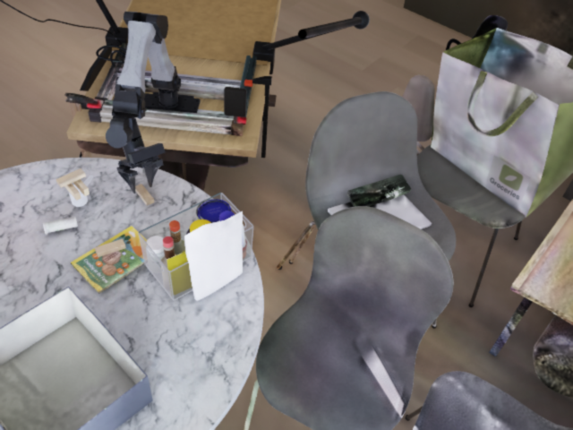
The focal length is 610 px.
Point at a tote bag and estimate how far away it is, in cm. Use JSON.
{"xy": [506, 149], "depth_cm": 214.1}
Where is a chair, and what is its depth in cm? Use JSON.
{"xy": [438, 174], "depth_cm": 233.6}
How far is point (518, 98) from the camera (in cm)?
200.6
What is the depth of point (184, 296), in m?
1.55
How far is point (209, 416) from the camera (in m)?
1.34
